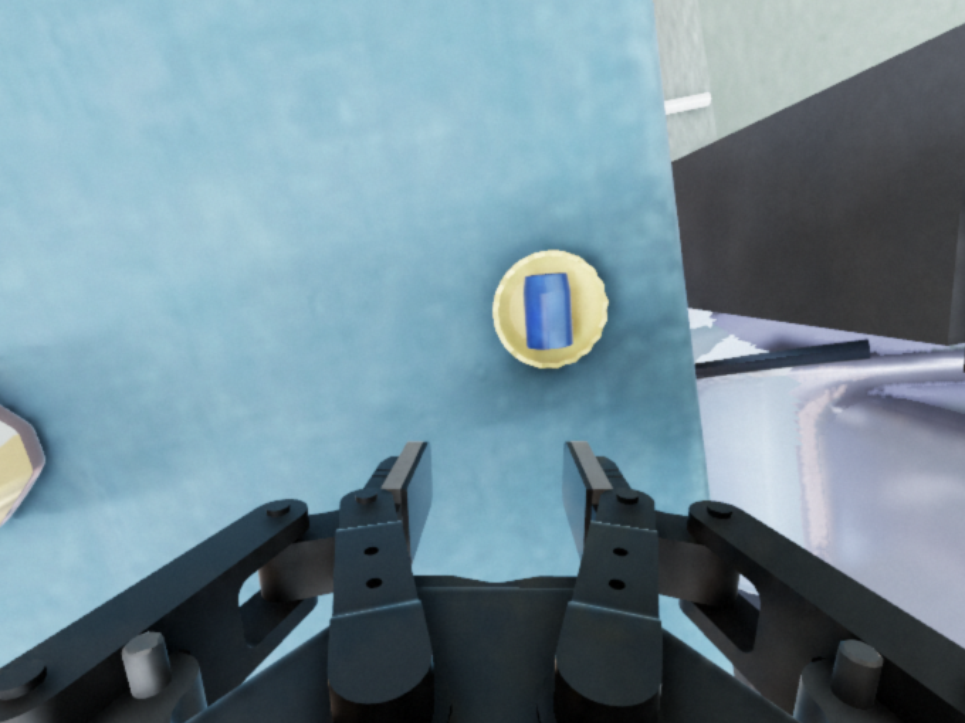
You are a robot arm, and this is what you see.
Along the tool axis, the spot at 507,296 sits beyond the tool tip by 65 millimetres.
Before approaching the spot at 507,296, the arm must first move 4 millimetres to the right and 51 millimetres up.
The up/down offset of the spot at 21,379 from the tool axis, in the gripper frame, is 19 millimetres up.
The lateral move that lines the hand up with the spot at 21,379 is 196 millimetres to the left.
